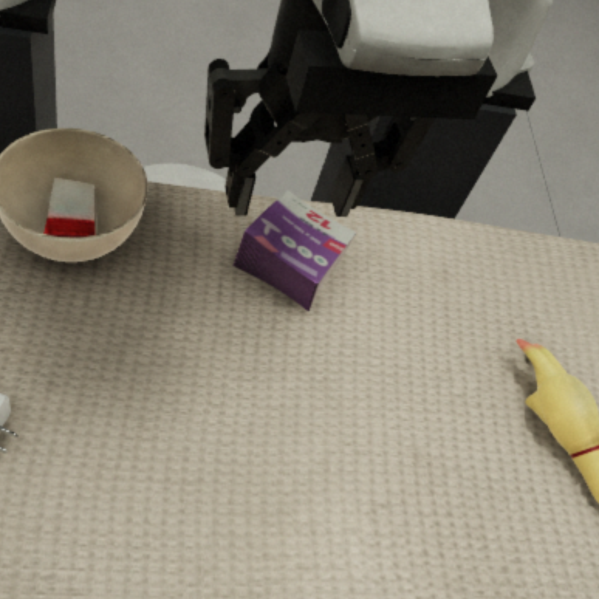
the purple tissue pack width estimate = 2.8 in.
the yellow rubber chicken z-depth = 21.8 in.
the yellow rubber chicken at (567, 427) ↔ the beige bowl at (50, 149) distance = 17.6 in.
